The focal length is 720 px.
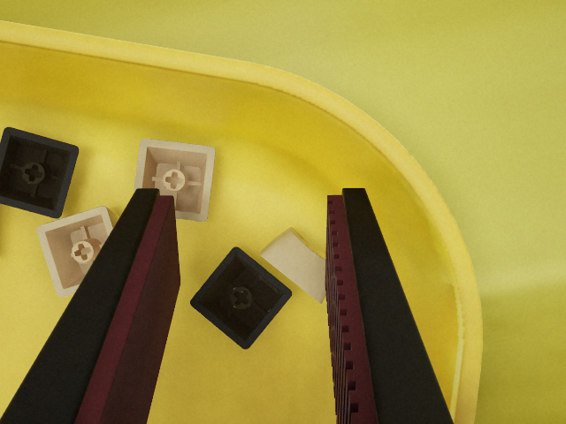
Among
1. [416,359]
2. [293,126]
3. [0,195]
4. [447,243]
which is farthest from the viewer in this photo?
[0,195]

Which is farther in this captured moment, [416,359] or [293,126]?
[293,126]

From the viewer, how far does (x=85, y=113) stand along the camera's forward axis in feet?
0.56

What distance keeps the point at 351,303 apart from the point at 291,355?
0.246 feet

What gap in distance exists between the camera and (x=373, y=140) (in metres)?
0.12

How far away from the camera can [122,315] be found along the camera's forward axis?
0.11 meters

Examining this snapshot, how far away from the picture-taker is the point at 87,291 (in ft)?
0.36

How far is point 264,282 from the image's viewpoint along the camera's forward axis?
0.18 m

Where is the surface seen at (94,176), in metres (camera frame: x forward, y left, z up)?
(0.180, 0.047, 0.009)

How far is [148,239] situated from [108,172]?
0.06m

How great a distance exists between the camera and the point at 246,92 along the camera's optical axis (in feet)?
0.42

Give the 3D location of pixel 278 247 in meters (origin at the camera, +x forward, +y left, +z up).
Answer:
(0.164, 0.001, -0.008)

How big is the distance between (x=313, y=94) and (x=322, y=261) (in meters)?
0.05

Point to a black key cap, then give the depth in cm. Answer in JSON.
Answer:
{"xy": [260, 298], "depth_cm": 17.8}

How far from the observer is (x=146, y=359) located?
0.381 ft

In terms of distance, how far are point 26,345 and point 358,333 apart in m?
0.11

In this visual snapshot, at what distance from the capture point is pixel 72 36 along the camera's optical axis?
0.400 ft

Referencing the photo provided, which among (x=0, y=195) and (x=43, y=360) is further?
(x=0, y=195)
